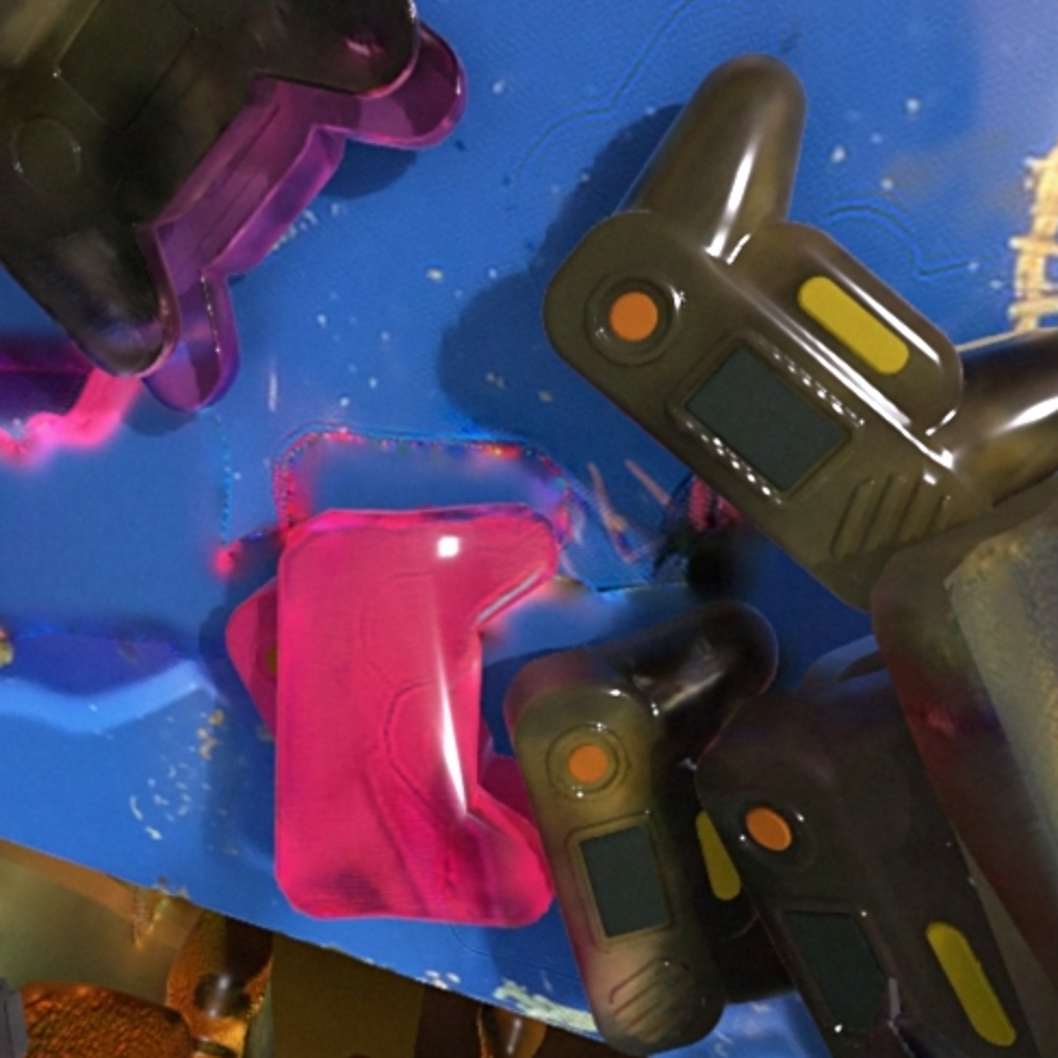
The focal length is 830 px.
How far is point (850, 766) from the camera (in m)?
0.167
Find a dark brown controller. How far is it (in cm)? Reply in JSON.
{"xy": [790, 449], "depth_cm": 17.5}
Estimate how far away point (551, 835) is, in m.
0.212
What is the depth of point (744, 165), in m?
0.168
